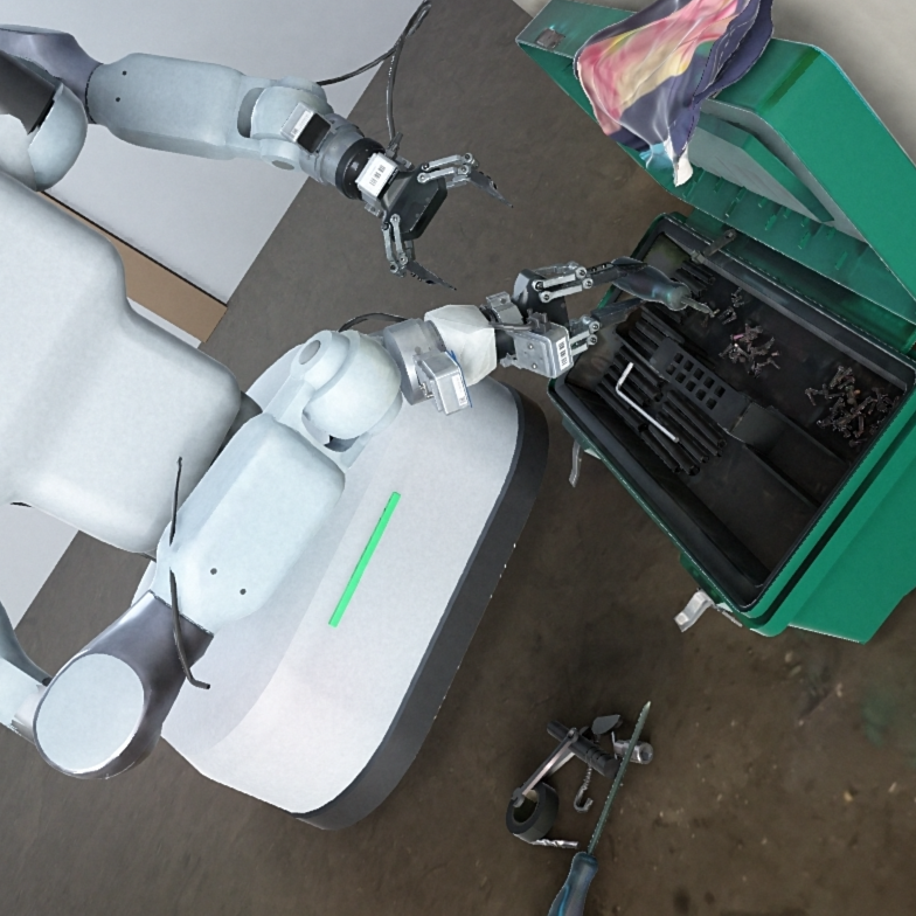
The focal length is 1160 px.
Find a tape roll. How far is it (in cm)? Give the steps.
Pixel: (532, 832)
Opposite edges: (517, 836), (547, 785)
Size in the image = sqrt((547 - 517)^2 + (836 - 785)^2) = 59 px
True size ≈ 5.7 cm
Depth = focal length * true size / size in the image = 1160 * 5.7 / 59 = 112.1 cm
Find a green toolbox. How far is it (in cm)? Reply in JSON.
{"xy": [853, 185], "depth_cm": 71.5}
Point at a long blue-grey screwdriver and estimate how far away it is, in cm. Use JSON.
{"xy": [561, 906], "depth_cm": 103.7}
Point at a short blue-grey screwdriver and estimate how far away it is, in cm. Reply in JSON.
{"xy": [654, 285], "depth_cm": 106.7}
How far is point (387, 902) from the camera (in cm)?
129.5
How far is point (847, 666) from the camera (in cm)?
95.0
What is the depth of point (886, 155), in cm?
71.3
